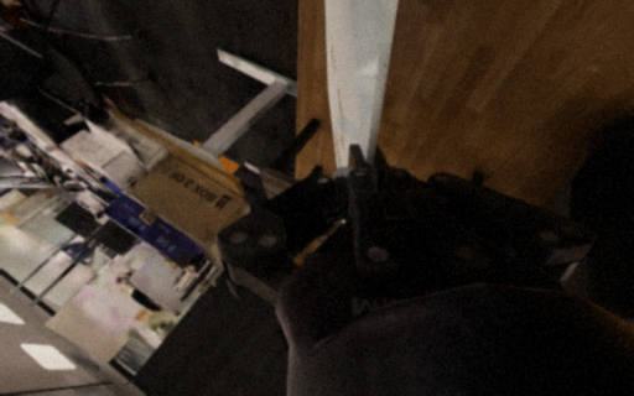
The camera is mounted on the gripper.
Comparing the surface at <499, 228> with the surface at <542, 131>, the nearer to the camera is the surface at <499, 228>.
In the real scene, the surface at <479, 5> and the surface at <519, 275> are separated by 39.4 cm, point to point.
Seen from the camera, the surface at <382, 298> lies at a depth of 7.3 cm.
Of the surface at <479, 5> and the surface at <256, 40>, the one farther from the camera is the surface at <256, 40>.
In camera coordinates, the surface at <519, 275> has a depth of 7.9 cm.
